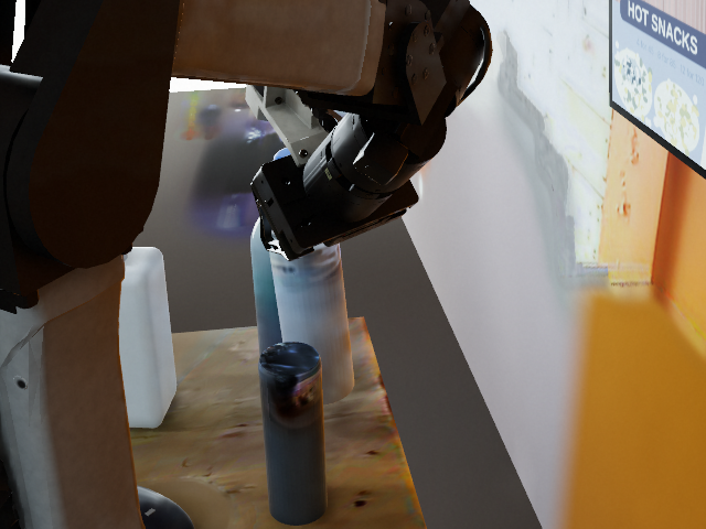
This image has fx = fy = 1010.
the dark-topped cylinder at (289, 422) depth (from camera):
0.709 metres
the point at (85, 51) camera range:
0.322 metres
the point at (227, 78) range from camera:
0.434 metres
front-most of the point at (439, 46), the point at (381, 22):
the point at (381, 22)
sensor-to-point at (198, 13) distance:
0.391 metres
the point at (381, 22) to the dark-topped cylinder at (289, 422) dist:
0.312 metres
